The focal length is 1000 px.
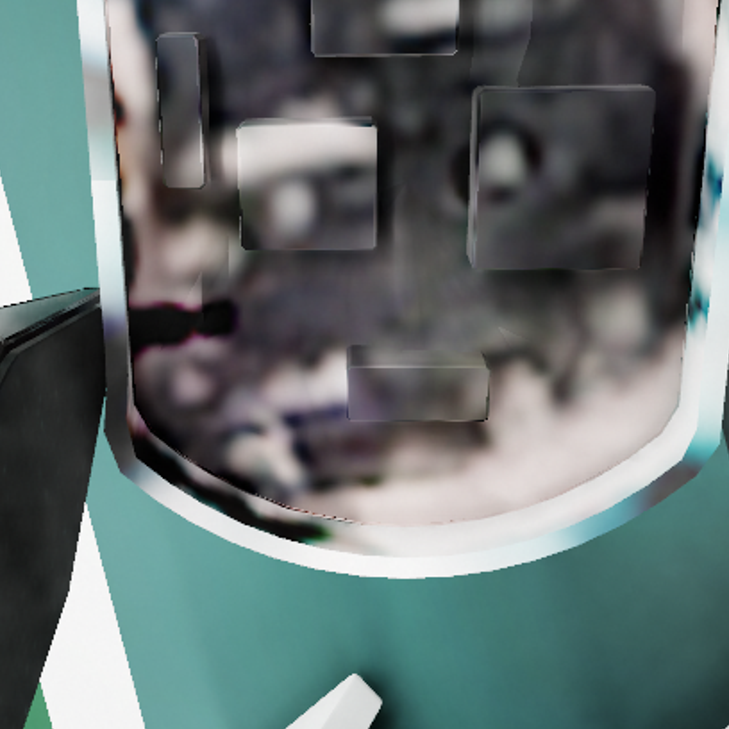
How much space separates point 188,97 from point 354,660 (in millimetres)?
234

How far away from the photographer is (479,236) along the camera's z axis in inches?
3.69

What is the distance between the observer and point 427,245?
0.326ft

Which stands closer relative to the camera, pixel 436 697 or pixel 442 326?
pixel 442 326

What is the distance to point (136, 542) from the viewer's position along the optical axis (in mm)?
316

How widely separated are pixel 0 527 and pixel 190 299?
0.108 feet

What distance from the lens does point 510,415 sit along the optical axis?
104 millimetres

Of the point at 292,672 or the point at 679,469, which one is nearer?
the point at 679,469

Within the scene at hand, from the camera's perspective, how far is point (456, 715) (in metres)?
0.287

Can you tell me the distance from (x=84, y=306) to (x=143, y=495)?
22.2cm

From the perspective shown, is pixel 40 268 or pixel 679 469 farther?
pixel 40 268

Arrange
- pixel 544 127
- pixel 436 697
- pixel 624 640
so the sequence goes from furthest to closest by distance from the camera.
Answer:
pixel 436 697, pixel 624 640, pixel 544 127

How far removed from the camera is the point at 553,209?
0.093 m

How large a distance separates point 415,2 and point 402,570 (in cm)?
5.7

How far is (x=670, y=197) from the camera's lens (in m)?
0.096

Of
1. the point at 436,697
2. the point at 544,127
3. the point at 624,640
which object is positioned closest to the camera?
the point at 544,127

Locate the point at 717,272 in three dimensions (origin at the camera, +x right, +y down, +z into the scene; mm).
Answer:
(33, -9, 95)

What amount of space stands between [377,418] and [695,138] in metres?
0.040

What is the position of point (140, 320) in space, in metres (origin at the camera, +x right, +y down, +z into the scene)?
(-0.023, -0.004, 0.101)

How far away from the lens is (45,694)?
0.346m

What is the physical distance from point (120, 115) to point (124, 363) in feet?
0.083

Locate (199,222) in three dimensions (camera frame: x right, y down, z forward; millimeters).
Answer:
(-16, -14, 98)

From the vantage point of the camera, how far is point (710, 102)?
94 millimetres
